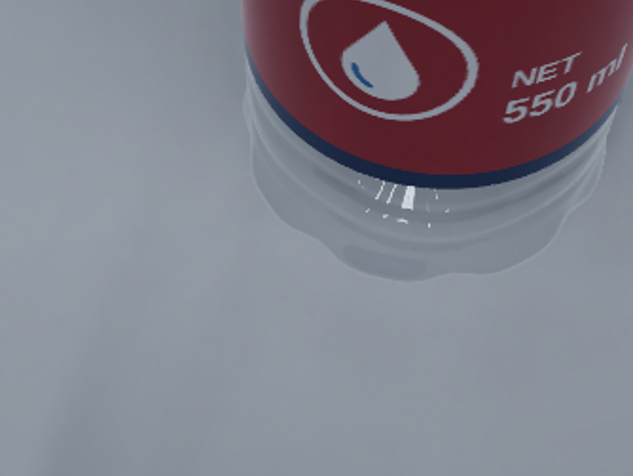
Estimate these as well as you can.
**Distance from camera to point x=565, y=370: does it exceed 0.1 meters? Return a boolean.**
True

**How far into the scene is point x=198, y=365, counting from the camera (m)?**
0.260 meters.

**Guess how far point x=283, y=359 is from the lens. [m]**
0.261 meters.

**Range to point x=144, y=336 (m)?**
0.263 meters.

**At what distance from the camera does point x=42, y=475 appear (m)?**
0.250 meters.

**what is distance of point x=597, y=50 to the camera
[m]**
0.217 meters.

